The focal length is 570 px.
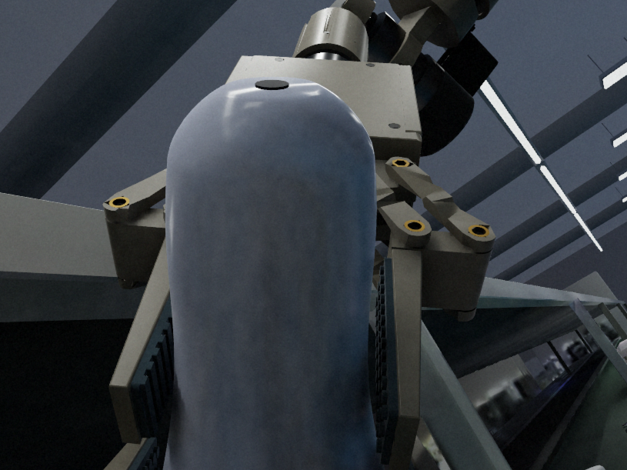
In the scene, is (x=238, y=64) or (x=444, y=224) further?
(x=238, y=64)

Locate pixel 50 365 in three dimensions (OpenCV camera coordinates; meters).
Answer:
(-0.183, 0.091, 0.395)

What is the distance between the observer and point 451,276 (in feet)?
0.559

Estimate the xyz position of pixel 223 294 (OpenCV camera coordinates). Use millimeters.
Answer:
(-17, 11, 109)

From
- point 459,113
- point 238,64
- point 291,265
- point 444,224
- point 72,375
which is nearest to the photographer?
point 291,265

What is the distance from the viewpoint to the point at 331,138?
0.099 metres

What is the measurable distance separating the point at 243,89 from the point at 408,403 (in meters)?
0.073

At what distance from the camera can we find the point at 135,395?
0.125m

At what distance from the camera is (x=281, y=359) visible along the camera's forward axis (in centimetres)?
11.9

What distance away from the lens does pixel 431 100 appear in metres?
0.385

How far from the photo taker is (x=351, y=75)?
25.4 cm

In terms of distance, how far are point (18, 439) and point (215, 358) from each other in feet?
1.594

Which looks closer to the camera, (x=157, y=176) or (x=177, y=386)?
(x=177, y=386)

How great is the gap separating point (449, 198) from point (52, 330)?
0.272 meters

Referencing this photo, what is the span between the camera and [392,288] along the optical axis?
6.03 inches

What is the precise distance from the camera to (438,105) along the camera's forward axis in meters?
0.387

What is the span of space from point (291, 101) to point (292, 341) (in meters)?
0.049
